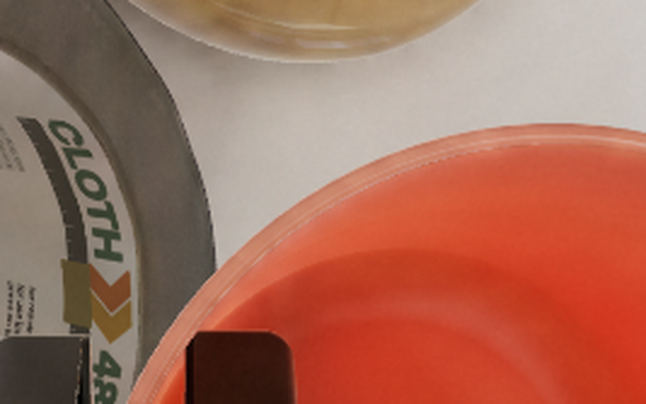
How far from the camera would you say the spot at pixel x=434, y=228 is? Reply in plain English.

Looking through the camera, the spot at pixel x=434, y=228 is about 0.131 metres away.

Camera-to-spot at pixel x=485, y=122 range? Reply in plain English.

In this image, the depth of the spot at pixel x=485, y=122 is roughly 0.341 metres.

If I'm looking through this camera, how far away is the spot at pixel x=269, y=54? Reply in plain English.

The z-distance from the camera to the spot at pixel x=269, y=54 is 0.285 metres.

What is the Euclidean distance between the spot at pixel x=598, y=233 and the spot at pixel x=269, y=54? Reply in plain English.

In the real scene, the spot at pixel x=598, y=233 and the spot at pixel x=269, y=54 are separated by 0.164 metres, point to point.

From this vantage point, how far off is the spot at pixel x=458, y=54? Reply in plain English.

The spot at pixel x=458, y=54 lies at roughly 0.333 metres from the camera.

